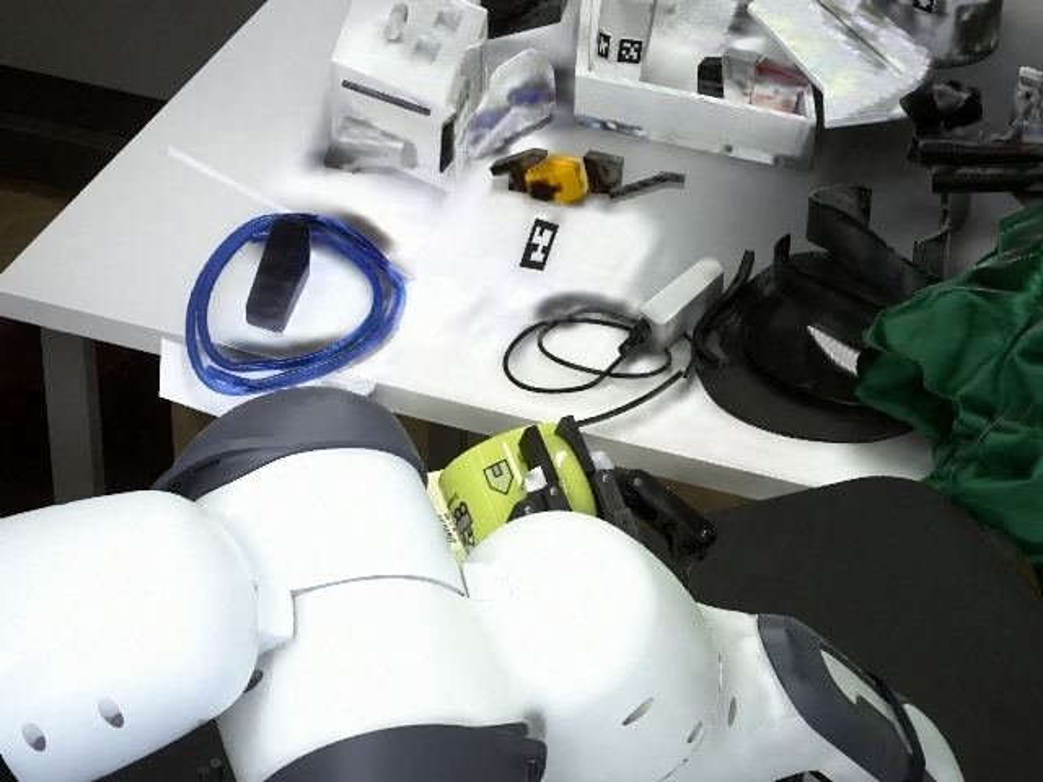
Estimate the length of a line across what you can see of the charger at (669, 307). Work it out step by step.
Physical size: about 3.6 cm
Endpoints: (657, 293), (689, 330)
Apparent size = sqrt((689 - 657)^2 + (330 - 293)^2) = 49 px
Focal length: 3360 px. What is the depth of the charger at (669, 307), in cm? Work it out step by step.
Depth = focal length * physical size / apparent size = 3360 * 3.6 / 49 = 246.9 cm
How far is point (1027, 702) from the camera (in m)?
2.004
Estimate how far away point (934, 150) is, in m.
2.392
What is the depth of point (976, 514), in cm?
218.4
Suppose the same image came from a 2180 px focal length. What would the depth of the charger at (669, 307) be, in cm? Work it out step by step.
Depth = focal length * physical size / apparent size = 2180 * 3.6 / 49 = 160.2 cm
